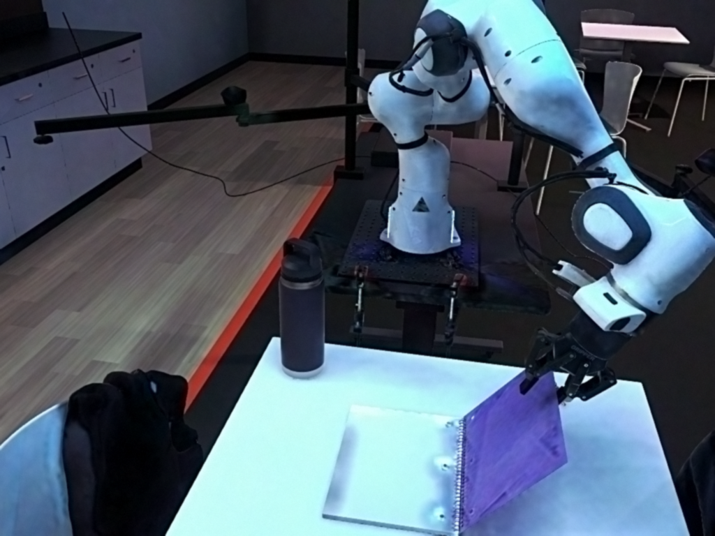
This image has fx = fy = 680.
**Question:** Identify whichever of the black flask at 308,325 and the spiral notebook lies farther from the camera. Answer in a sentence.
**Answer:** Of the black flask at 308,325 and the spiral notebook, the more distant from the viewpoint is the black flask.

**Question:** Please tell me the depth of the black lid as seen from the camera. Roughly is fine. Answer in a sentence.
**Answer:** Seen from the camera, the black lid lies at a depth of 1.2 m.

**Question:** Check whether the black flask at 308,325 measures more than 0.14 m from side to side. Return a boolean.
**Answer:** False

